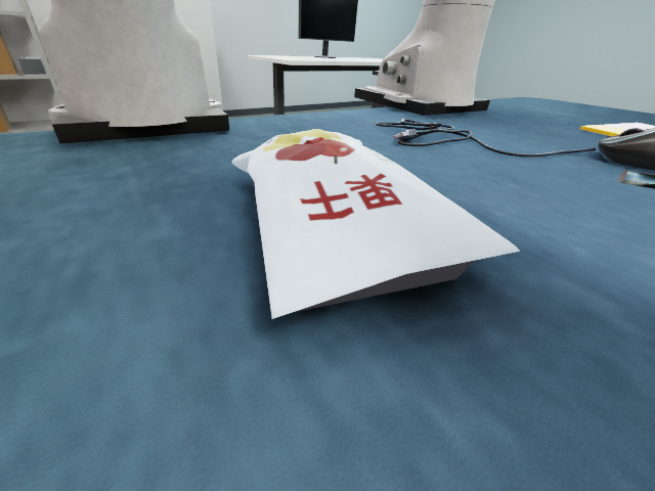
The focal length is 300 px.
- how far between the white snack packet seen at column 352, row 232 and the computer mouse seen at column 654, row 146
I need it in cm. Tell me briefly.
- I get 37.7cm.
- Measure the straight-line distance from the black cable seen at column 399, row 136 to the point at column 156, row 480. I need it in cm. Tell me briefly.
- roughly 35.4cm
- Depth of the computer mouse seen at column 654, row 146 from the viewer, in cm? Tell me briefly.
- Roughly 31.6cm.
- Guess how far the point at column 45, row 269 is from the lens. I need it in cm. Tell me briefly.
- Around 13.6cm.
